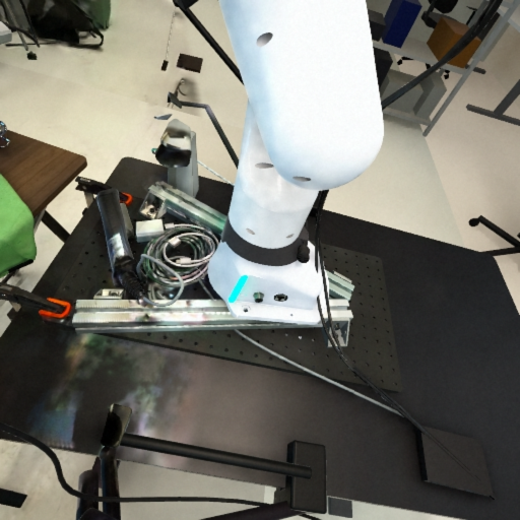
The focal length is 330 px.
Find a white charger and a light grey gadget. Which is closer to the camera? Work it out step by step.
White charger: pixel (154, 230), depth: about 63.2 cm
Light grey gadget: pixel (180, 176), depth: about 70.8 cm
Comparison: 63.2 < 70.8
Closer to the camera: white charger
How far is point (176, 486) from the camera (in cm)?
101.3
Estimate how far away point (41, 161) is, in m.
0.73
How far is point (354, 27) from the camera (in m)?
0.24
